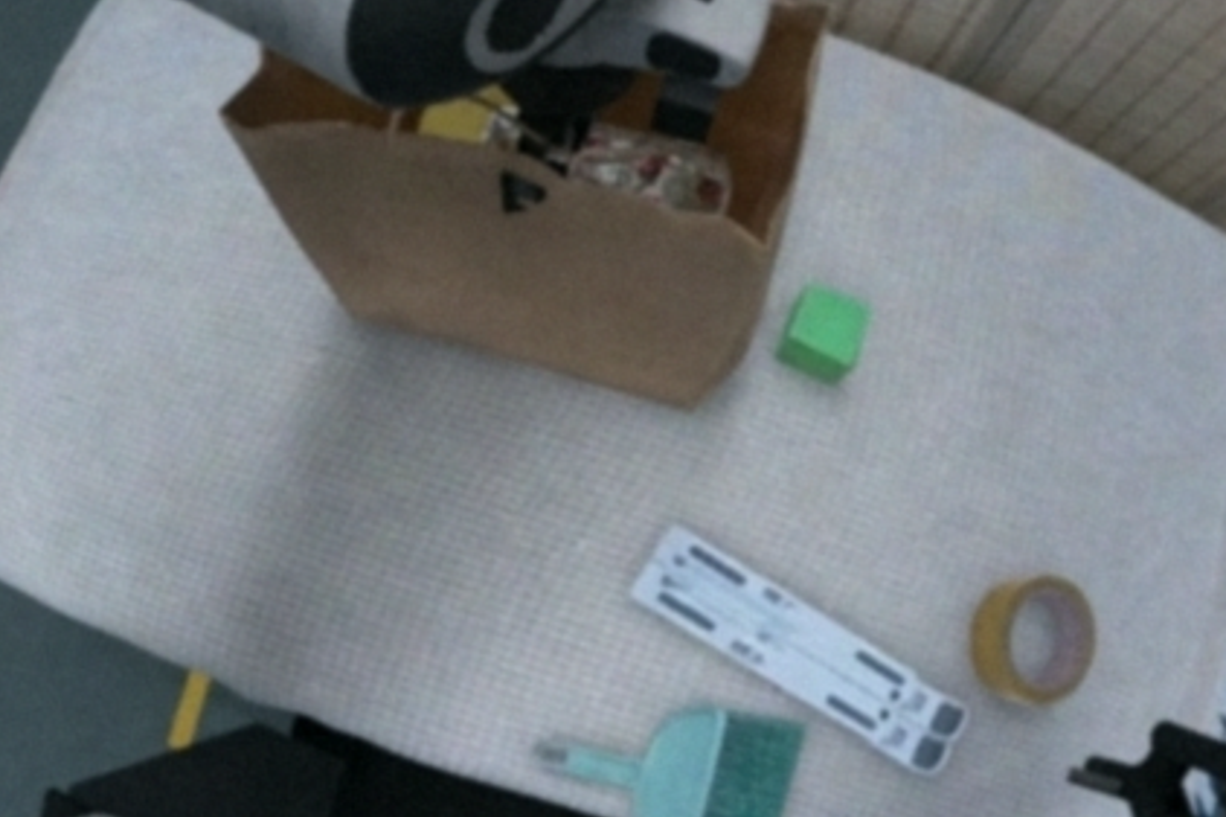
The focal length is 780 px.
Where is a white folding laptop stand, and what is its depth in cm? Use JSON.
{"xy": [884, 684], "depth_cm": 54.9}
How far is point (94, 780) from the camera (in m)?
0.566
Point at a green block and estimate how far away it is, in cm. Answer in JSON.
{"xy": [841, 321], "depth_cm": 54.3}
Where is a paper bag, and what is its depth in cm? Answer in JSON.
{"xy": [655, 327], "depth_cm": 44.5}
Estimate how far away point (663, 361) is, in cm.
49.3
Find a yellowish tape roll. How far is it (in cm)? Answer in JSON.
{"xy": [997, 675], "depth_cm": 53.4}
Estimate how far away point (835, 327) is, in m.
0.542
